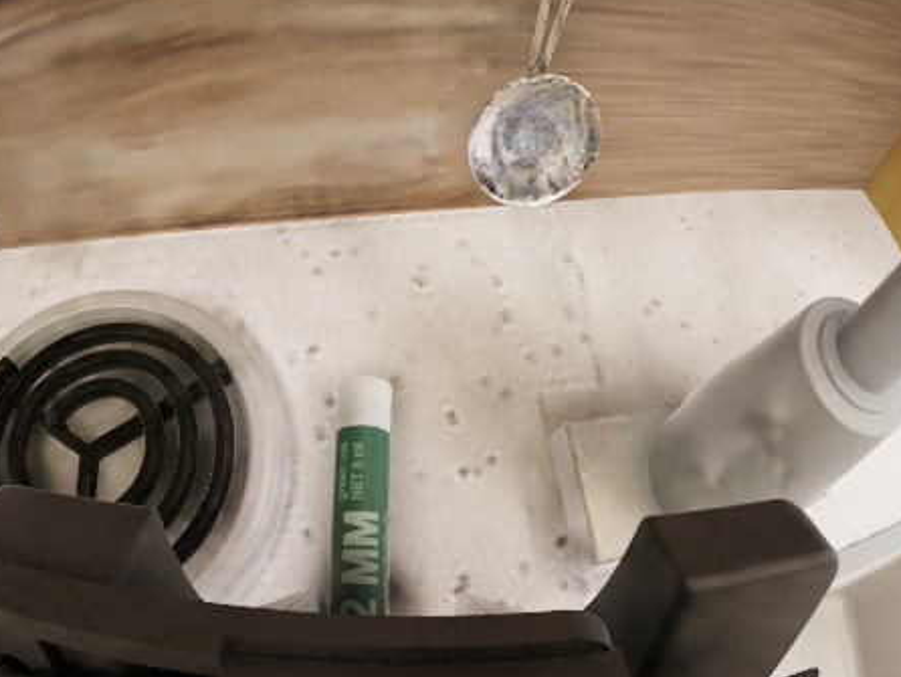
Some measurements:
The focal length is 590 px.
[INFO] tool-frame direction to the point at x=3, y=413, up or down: Up.
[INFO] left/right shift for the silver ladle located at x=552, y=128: Right by 1.8 inches.
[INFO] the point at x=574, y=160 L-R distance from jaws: Right by 2.2 inches.
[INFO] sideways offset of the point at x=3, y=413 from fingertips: Left by 5.2 inches.
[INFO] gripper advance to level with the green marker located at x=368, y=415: 1.7 inches.
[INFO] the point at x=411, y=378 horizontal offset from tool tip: Right by 0.3 inches.
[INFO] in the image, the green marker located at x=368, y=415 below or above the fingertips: Above.
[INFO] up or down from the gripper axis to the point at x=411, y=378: Up.
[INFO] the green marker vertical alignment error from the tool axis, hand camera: Up by 1.4 inches.
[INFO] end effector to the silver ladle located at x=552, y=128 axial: 2.4 inches.
